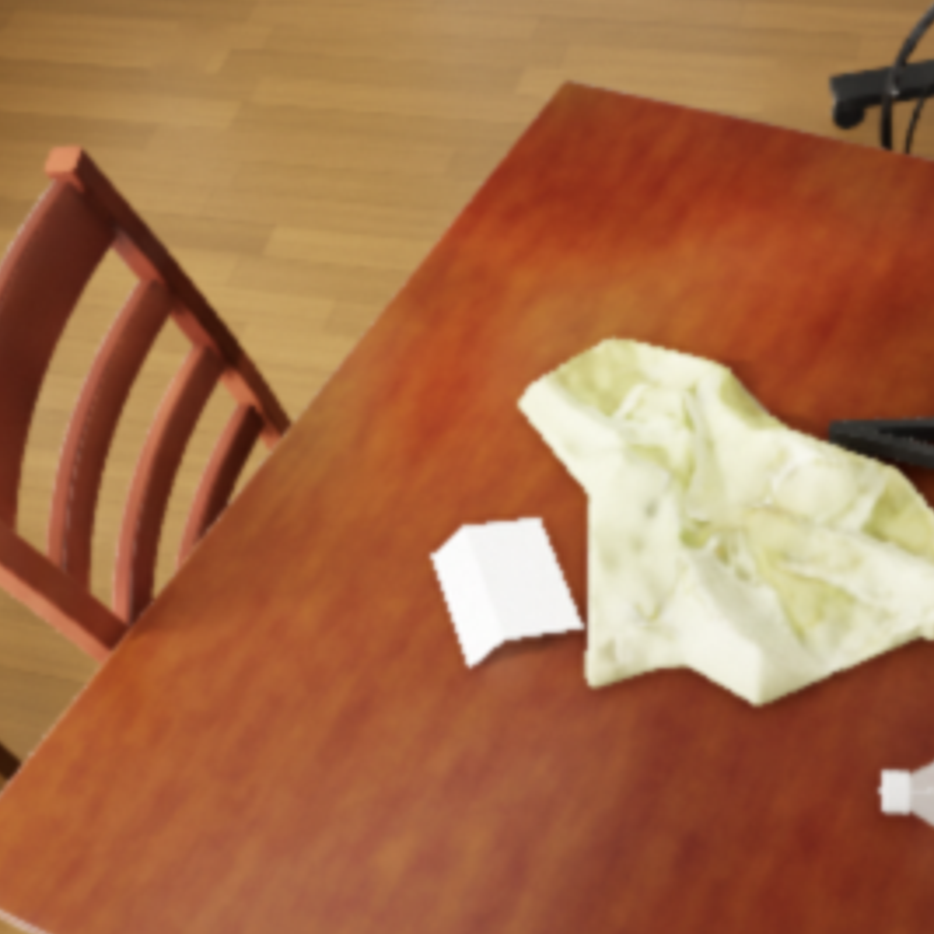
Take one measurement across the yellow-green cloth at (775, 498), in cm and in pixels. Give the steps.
Physical span ≈ 27.0 cm
Edge pixels: (588, 545), (898, 469)
Span in pixels = √((898 - 588)² + (545 - 469)²) = 319 px
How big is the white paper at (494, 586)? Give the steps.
Physical span ≈ 10.1 cm
Edge pixels: (447, 603), (559, 565)
Span in pixels = √((559 - 447)² + (603 - 565)²) = 118 px
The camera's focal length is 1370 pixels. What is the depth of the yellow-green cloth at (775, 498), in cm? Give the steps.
Depth = focal length × physical span / span in pixels = 1370 × 27.0 / 319 = 116.0 cm
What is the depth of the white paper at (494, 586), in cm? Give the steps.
Depth = focal length × physical span / span in pixels = 1370 × 10.1 / 118 = 117.3 cm
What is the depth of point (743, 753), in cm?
106.4
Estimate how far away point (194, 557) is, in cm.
123.5
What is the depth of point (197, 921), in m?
1.049
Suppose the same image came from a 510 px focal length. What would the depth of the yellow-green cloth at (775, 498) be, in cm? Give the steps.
Depth = focal length × physical span / span in pixels = 510 × 27.0 / 319 = 43.2 cm
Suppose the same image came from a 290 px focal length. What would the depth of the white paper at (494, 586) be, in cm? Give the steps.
Depth = focal length × physical span / span in pixels = 290 × 10.1 / 118 = 24.8 cm
